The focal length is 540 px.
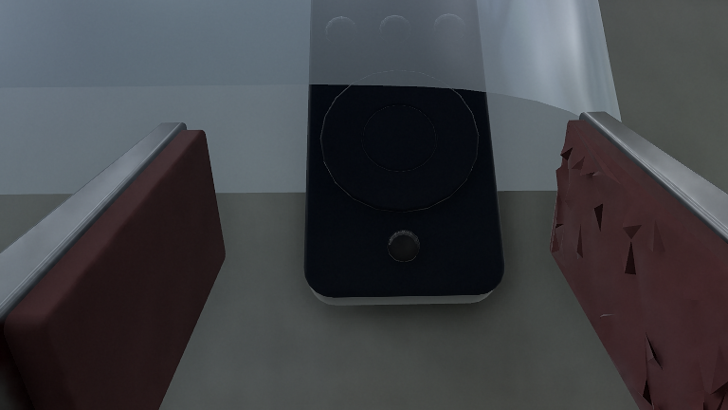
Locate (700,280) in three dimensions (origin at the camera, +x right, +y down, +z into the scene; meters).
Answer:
(0.028, 0.006, 0.044)

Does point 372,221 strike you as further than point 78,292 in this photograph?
Yes

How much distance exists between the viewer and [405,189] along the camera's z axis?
0.333 ft

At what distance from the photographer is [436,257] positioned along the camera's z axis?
0.321ft

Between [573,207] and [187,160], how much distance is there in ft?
0.168

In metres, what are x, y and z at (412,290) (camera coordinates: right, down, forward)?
(0.009, 0.015, 0.096)

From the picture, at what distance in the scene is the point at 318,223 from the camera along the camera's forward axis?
10.1cm

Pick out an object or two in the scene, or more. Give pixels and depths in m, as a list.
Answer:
- black remote control (429, 152): 0.104 m

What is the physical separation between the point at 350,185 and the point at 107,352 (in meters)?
0.061

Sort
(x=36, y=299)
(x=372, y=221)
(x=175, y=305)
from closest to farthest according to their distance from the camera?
(x=36, y=299) → (x=175, y=305) → (x=372, y=221)

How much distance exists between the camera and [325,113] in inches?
4.29

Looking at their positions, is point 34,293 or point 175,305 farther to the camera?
point 175,305

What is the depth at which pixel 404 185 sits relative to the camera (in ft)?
0.334

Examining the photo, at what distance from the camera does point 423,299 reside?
0.325 ft

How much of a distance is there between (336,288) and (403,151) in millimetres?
29

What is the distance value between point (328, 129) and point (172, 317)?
2.13 inches

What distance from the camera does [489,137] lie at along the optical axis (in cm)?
10.6

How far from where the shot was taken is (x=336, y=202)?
0.102 m
